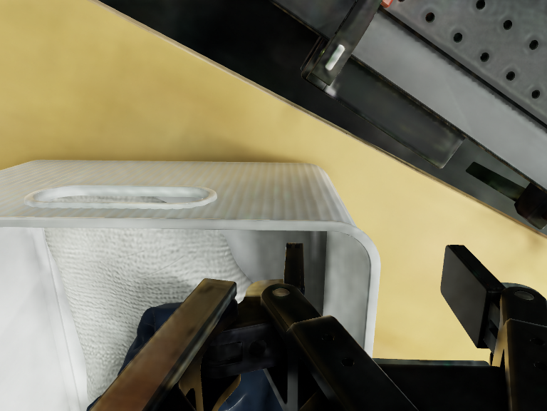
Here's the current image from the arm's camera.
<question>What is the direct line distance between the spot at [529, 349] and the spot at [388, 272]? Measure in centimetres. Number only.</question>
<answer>30.7</answer>
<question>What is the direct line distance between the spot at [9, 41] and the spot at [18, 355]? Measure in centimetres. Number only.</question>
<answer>26.2</answer>
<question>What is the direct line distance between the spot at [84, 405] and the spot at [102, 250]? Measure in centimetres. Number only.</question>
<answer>20.5</answer>
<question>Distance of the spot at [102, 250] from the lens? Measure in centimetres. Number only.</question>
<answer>35.4</answer>
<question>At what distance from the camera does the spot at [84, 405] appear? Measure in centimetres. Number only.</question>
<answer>44.6</answer>
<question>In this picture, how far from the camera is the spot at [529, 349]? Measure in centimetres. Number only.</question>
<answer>8.5</answer>
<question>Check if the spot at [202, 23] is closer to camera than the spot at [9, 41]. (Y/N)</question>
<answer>N</answer>
